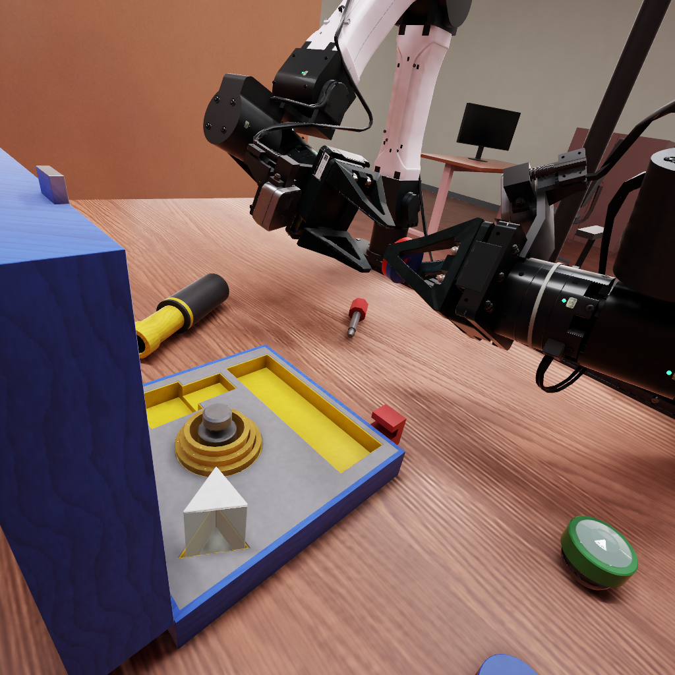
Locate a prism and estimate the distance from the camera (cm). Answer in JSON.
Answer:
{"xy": [207, 529], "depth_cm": 20.8}

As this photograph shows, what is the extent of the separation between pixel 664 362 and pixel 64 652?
0.294 meters

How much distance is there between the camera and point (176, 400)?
1.117 ft

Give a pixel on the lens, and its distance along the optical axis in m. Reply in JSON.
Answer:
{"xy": [588, 538], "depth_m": 0.258}

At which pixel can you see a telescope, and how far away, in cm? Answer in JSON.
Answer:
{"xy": [183, 314], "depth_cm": 43.1}

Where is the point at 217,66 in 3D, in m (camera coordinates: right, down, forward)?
(-0.265, -0.596, 0.884)

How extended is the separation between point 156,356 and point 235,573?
25.8cm

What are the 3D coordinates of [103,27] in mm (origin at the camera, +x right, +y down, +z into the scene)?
(-427, -567, 734)

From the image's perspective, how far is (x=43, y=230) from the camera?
99 mm

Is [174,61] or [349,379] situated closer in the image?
[349,379]

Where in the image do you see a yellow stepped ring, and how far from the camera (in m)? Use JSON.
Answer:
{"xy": [190, 453], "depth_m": 0.259}

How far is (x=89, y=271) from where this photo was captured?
9.2cm

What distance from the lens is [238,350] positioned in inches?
17.24

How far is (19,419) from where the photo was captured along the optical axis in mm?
96

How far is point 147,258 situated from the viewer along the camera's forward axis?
2.030 feet

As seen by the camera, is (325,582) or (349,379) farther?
(349,379)

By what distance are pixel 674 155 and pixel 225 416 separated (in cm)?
28.1

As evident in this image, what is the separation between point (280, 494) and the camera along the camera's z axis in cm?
25.5

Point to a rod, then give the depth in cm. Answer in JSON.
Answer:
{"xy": [358, 306], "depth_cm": 52.8}

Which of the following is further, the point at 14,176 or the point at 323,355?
the point at 323,355

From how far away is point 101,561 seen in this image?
136mm

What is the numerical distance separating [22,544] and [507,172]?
30.7 cm
